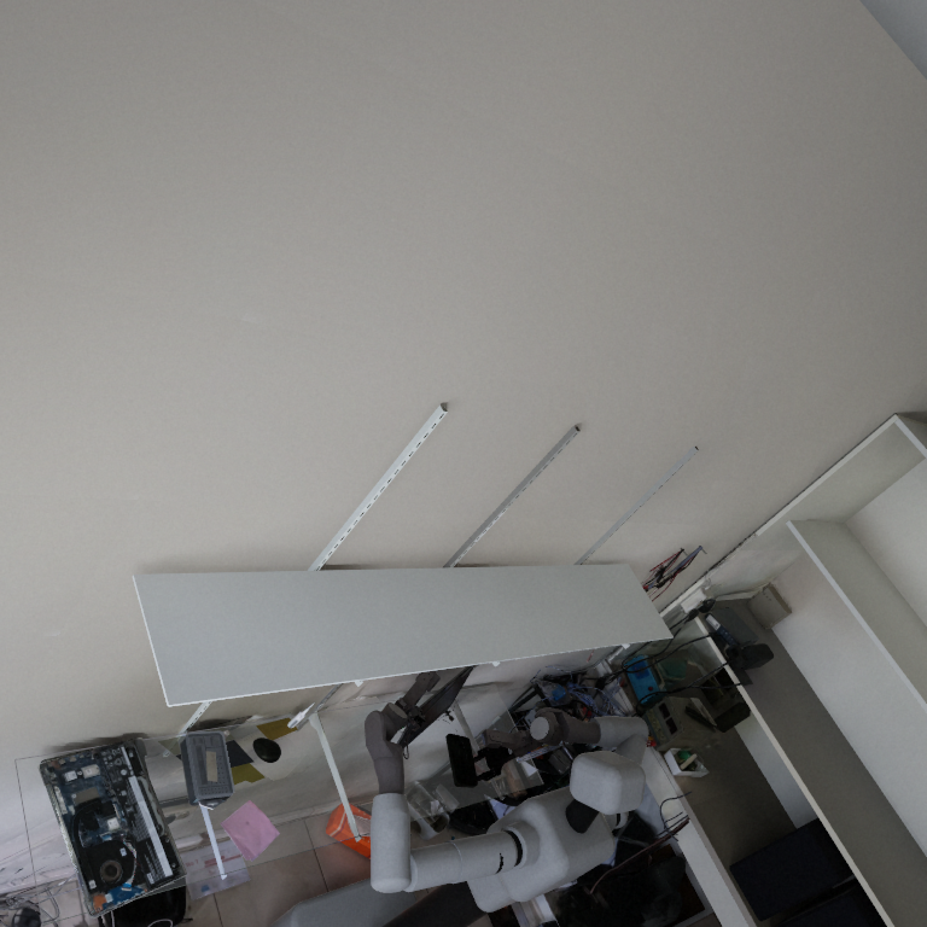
- Compared to 0.1 m, is the laptop bottom case at (x=88, y=808) wider?
- yes
- Hey, how wide's the pink cleaning cloth in m? No need to be exact.
- roughly 0.1 m
- Depth to the clear plastic container at (x=213, y=759), please. In m, please. No need to be exact.
- Roughly 2.0 m.
- Check the length of the clear plastic container at (x=213, y=759). In m, please. No need to be exact.
- That's around 0.2 m.
- Along whichever side is longest, how long is the laptop bottom case at (x=88, y=808) in m? No need to be exact.
- Estimated 0.3 m.
